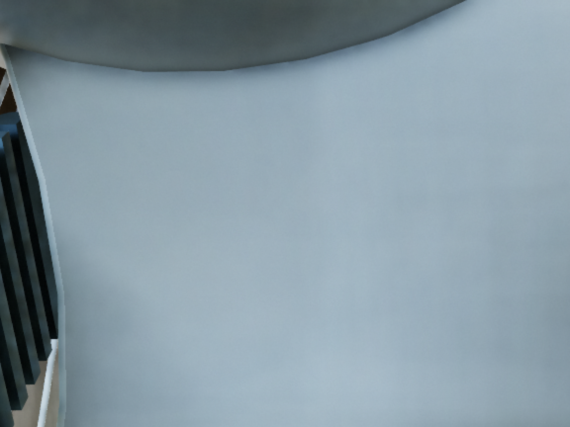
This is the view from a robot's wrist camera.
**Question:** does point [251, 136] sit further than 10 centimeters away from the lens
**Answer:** No

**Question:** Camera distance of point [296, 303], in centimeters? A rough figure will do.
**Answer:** 7 centimeters

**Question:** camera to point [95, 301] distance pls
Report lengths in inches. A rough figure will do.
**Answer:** 3 inches

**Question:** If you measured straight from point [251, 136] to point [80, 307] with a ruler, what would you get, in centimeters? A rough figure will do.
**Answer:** 2 centimeters

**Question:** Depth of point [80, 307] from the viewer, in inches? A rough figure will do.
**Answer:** 3 inches

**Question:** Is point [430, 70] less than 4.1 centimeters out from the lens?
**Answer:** No

